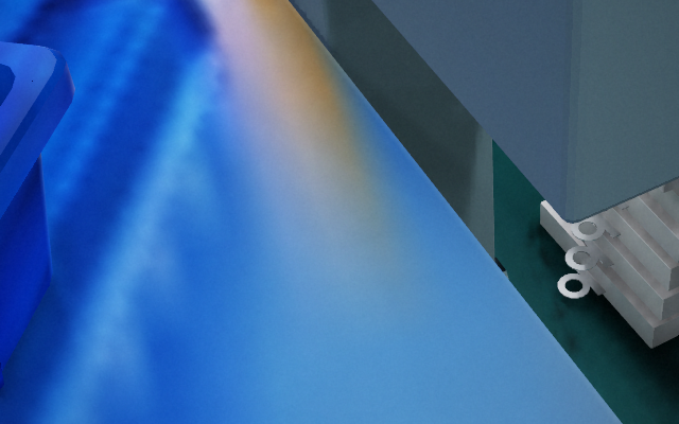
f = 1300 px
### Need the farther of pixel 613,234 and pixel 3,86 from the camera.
pixel 613,234

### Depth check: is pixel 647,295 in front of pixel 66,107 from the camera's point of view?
no

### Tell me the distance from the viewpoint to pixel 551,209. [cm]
53.6 centimetres

